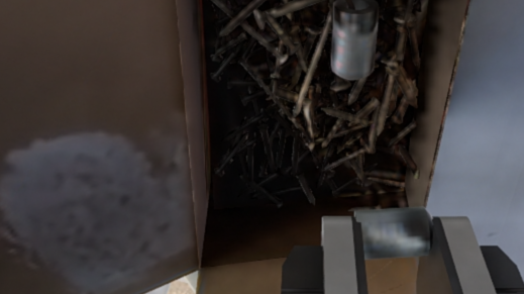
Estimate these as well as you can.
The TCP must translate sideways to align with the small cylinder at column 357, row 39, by 0.004 m to the left.
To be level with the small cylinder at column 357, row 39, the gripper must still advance 0.052 m.
